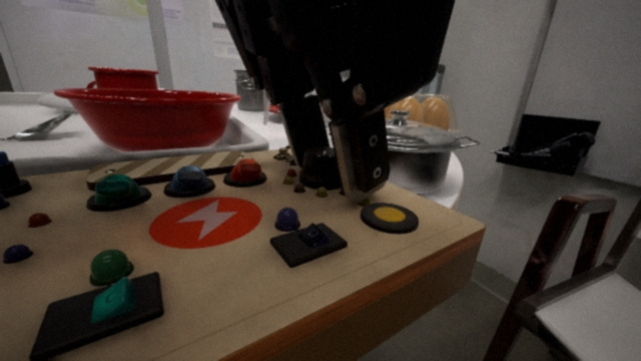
[request] From the camera, how far is the spoon seen at x=34, y=131, in inches? No need to be exact. Answer in JSON.
[reply] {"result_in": 12}
[request] From the camera, how far is the red bowl seen at x=123, y=111, in inches? No need to be exact. Answer in JSON.
[reply] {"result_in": 9}
[request] From the camera, how far is the point at x=354, y=222, in inches? No need to be exact. Answer in JSON.
[reply] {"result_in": 4}
[request] From the camera, how far is the chair seen at x=577, y=331, in inches? No need to be exact. Answer in JSON.
[reply] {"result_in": 18}
[request] From the camera, how far is the point at x=155, y=14, in inches? No need to be exact. Answer in JSON.
[reply] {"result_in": 52}
[request] From the camera, how far is the point at x=160, y=59, in inches? No need to be exact. Answer in JSON.
[reply] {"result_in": 55}
[request] please estimate depth for the point at x=474, y=78
Answer in inches. No need to be exact. Answer in JSON.
[reply] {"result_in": 42}
